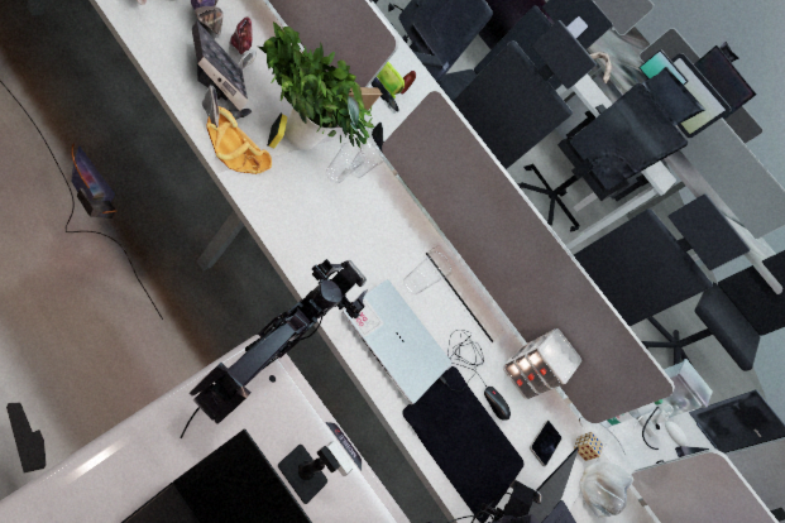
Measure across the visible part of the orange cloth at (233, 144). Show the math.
Physical size ≈ 22.7 cm
Edges: (208, 118), (260, 172)
Apparent size = √((260 − 208)² + (172 − 118)²) = 75 px
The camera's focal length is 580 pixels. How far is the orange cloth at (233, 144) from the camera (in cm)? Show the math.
Depth = focal length × physical size ÷ apparent size = 580 × 22.7 ÷ 75 = 175.5 cm
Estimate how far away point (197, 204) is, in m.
2.54
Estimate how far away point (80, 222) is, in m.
2.20
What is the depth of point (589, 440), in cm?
187.5
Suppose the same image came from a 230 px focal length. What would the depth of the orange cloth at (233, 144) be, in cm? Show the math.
Depth = focal length × physical size ÷ apparent size = 230 × 22.7 ÷ 75 = 69.6 cm
